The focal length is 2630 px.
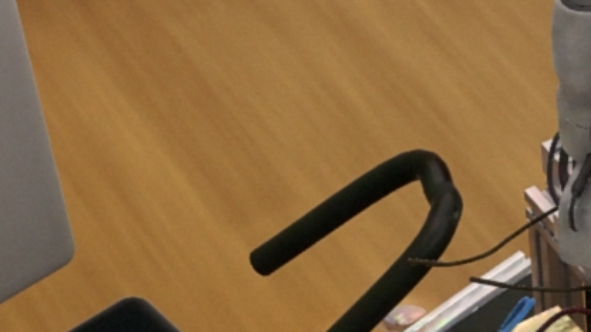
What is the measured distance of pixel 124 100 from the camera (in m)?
3.94

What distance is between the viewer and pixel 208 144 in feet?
12.62

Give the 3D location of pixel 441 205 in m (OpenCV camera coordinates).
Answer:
(0.153, 0.041, 2.769)

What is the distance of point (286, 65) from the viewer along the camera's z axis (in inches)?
155.67

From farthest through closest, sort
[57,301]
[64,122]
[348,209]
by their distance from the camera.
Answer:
[64,122]
[57,301]
[348,209]

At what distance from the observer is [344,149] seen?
3.80 meters

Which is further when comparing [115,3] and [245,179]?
[115,3]

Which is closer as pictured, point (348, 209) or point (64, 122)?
point (348, 209)

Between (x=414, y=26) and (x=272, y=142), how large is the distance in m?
0.32

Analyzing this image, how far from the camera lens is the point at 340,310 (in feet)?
11.70

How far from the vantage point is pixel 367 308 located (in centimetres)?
278.3

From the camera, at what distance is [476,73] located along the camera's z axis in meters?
3.89

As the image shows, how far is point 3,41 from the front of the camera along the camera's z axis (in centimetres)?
272.1

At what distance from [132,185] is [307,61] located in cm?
34.9

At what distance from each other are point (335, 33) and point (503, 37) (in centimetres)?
25.6

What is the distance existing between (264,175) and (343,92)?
201 mm

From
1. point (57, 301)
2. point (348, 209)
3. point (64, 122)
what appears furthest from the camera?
point (64, 122)

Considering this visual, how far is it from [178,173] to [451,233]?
3.598 feet

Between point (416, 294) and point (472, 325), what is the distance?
11.1 centimetres

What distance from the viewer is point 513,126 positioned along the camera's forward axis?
3794mm

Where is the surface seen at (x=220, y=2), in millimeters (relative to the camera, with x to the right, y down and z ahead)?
(-116, -254, 4085)

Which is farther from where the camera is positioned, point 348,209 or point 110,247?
point 110,247

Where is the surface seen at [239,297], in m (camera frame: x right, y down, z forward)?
(-0.077, 0.180, 3.606)
